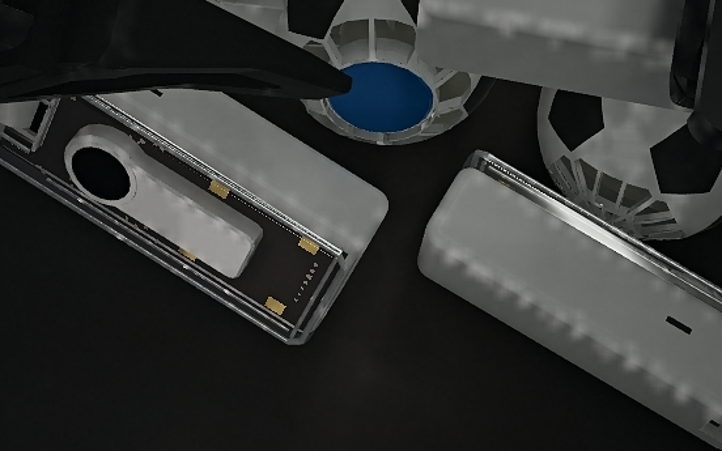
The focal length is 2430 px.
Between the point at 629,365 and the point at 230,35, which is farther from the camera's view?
the point at 629,365

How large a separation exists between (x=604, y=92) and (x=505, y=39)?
3.6 cm

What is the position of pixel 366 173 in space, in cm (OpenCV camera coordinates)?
(0.2, -1.5, 67.8)

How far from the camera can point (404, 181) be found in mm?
679

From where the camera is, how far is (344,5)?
62.6 centimetres

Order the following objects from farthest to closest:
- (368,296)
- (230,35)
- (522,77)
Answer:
(368,296) > (522,77) > (230,35)

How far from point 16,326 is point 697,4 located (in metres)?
0.254

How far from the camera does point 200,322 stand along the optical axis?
0.665 m

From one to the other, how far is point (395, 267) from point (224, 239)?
0.060 metres

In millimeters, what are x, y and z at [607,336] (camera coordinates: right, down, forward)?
(64, 29, 629)

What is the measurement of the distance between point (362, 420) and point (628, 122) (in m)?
0.111

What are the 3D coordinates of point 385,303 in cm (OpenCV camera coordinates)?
(0.7, 2.2, 67.1)

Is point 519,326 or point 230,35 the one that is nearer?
point 230,35

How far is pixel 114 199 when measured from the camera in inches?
25.27

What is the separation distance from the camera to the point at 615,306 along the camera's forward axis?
63.1cm

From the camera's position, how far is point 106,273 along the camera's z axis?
66.5 cm

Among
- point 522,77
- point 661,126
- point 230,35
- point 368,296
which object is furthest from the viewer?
point 368,296

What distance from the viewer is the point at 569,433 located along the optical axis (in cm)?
66.9

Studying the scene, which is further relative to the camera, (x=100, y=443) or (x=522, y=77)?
(x=100, y=443)

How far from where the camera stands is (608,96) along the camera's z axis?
0.564 m

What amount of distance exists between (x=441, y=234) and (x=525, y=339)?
55 mm

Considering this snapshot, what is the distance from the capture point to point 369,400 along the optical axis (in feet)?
2.183

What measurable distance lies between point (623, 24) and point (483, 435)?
173 millimetres
